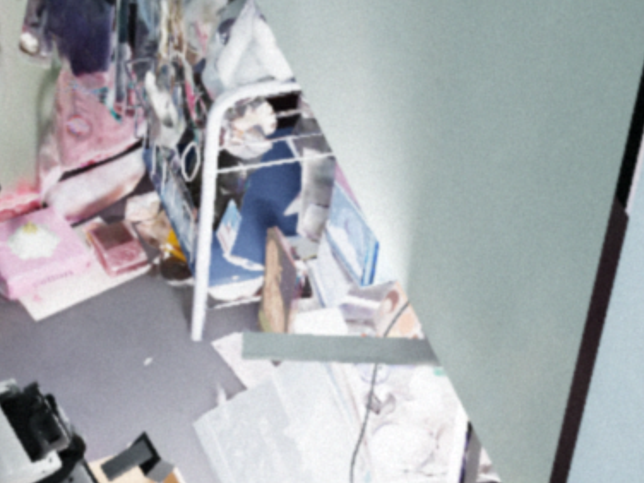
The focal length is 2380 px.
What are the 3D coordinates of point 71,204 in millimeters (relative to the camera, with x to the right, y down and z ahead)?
(-306, -45, 2896)

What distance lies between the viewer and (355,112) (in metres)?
2.165

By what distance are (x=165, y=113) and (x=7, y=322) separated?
1.077ft

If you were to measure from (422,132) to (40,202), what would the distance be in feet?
3.246

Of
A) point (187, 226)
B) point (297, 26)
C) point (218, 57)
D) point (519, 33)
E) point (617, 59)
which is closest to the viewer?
point (617, 59)

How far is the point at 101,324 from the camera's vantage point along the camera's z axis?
2772 millimetres

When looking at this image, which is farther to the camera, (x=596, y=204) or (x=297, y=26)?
(x=297, y=26)

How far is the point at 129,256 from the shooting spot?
283.1 cm

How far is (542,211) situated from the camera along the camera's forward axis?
178.4 centimetres

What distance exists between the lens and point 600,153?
1.667 metres

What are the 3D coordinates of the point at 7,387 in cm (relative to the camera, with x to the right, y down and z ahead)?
(-28.5, 13.3, 215.3)

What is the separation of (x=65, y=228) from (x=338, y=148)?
27.29 inches

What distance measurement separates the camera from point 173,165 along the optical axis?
9.209 ft

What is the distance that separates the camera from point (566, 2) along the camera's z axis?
5.516 feet

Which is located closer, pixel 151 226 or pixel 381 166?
pixel 381 166

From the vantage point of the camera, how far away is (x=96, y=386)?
269.9cm

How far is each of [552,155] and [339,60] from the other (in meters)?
0.472

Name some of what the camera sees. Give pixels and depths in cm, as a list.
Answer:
- pale pink packet (103,185): 292.0 cm
- white flower ornament (24,235): 279.4 cm
- pink small carton (65,262): 279.3 cm
